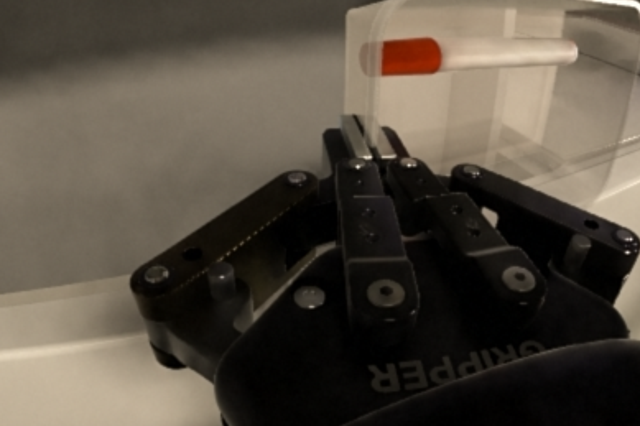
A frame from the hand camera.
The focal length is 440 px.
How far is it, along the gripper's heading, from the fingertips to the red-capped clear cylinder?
about 0.022 metres

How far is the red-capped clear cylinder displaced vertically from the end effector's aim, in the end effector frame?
up: 0.031 metres

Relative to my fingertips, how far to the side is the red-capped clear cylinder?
right: 0.065 metres

